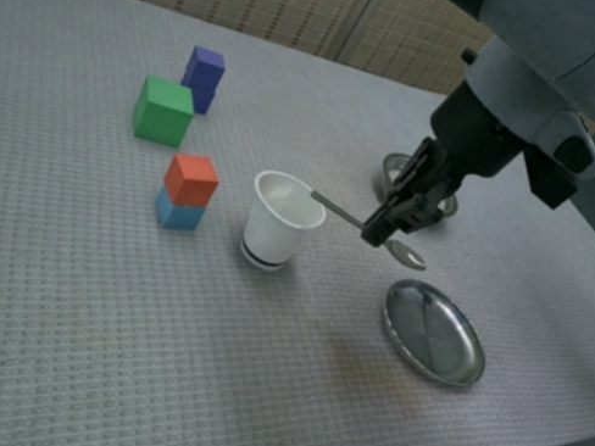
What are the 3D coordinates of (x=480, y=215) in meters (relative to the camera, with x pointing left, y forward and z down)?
(-0.311, 0.951, -0.013)

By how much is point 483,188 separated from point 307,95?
14.45 inches

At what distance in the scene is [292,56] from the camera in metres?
1.020

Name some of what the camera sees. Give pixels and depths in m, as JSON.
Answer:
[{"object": "orange block", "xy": [181, 174], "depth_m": 0.546}, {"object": "spoon", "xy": [399, 254], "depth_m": 0.558}, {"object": "silver plate", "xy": [427, 321], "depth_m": 0.678}, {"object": "white cup", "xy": [288, 226], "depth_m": 0.552}, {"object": "green block", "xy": [154, 117], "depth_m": 0.645}, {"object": "blue block", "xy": [183, 213], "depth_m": 0.575}]

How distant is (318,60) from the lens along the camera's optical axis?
1.069 metres

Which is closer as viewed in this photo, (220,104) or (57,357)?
(57,357)

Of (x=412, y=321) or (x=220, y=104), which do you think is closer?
(x=412, y=321)

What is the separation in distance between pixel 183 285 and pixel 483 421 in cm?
34.7

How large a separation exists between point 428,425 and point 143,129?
0.437 meters

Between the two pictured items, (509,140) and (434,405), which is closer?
(509,140)

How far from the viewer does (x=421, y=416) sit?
1.861 ft

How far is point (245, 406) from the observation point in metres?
0.484

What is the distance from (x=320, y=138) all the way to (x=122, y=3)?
34.4 centimetres

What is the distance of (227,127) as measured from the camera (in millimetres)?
763

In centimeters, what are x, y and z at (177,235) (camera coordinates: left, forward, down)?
(11.8, 58.4, 1.3)

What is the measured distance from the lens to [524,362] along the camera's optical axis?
715mm

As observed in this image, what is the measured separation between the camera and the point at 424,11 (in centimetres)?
125.3

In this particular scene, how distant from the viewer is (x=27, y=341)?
1.439 ft
